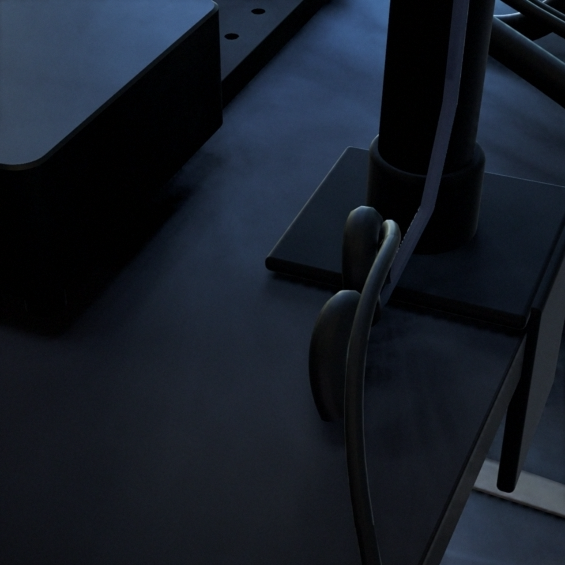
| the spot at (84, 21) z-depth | 38.5 centimetres. |
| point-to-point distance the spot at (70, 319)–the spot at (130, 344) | 2.2 centimetres. |
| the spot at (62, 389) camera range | 33.3 centimetres. |
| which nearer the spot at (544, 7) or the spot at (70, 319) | The spot at (70, 319). |
